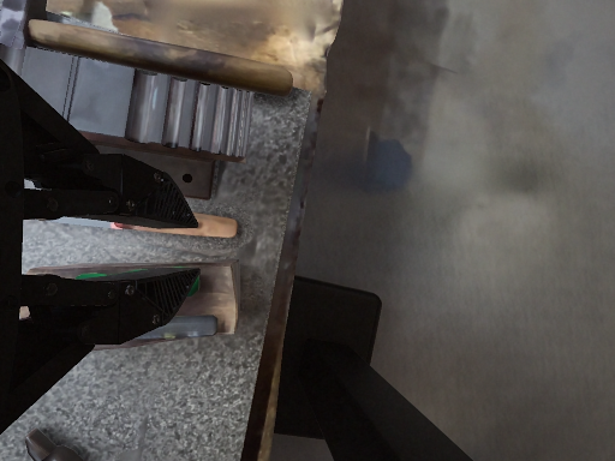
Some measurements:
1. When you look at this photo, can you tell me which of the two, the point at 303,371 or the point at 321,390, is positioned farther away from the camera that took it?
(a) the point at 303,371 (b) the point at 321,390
(a)
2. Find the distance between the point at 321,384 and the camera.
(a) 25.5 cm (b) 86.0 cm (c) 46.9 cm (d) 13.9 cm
(b)
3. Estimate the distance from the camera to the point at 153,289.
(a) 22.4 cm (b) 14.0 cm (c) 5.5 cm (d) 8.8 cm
(b)
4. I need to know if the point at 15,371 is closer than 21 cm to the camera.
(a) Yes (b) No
(a)
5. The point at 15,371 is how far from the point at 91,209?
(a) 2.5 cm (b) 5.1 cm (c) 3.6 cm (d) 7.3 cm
(b)
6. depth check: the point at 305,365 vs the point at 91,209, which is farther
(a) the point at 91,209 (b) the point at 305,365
(b)
